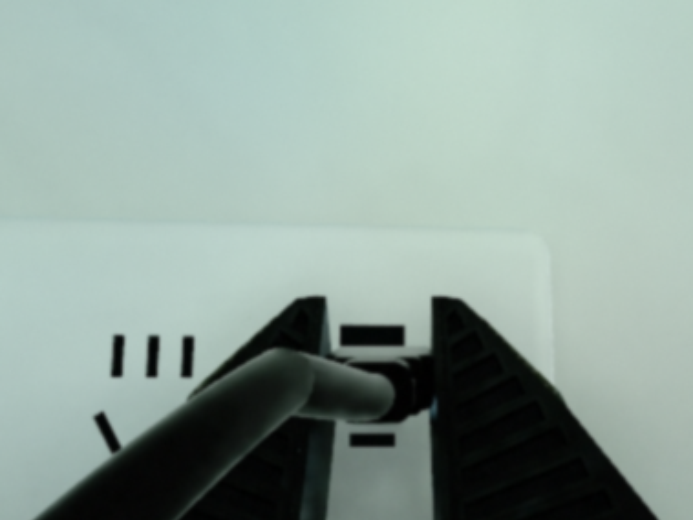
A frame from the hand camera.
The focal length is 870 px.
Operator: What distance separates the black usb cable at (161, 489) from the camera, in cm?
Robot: 4.7 cm
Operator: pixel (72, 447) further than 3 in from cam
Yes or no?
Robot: Yes
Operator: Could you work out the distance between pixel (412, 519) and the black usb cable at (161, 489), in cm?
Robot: 12.0 cm
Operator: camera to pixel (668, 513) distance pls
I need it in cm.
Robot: 16.4 cm
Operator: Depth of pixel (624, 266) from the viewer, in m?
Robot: 0.174 m
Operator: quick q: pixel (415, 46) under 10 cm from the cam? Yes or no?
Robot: No
